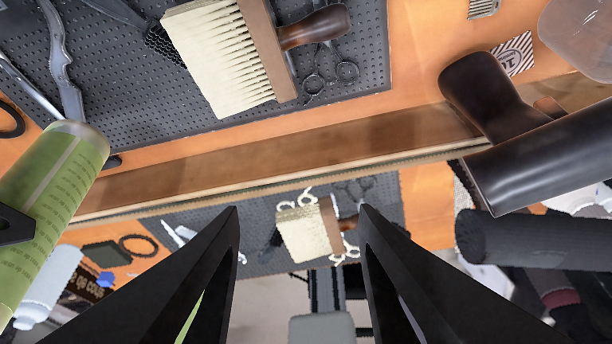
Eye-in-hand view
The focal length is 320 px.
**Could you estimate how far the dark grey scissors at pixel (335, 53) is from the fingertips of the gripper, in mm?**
I'd put it at 241 mm.

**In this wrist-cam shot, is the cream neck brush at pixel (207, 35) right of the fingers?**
No.

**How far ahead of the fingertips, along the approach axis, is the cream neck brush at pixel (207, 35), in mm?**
193 mm forward.

